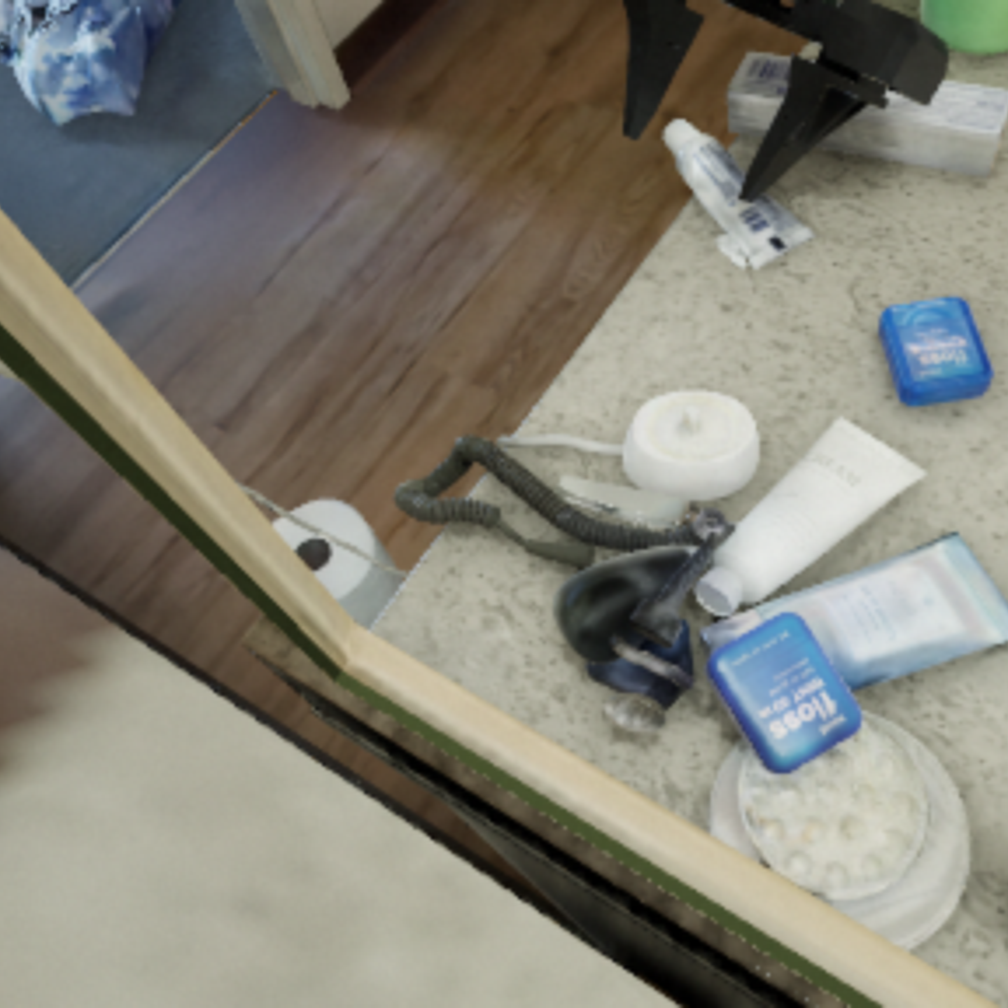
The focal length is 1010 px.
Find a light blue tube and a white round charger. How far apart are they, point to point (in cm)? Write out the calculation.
Light blue tube: at (897, 596), depth ≈ 40.4 cm
White round charger: at (705, 428), depth ≈ 44.8 cm
Gap across the image ≈ 10.1 cm
Depth gap = 44.8 - 40.4 = 4.4 cm
Total distance = sqrt(gap across the image^2 + depth gap^2) = sqrt(10.1^2 + 4.4^2) = 11.0 cm
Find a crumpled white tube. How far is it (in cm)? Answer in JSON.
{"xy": [715, 162], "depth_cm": 53.9}
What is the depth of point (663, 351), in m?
0.502
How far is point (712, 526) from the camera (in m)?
0.431
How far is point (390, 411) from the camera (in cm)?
159.6
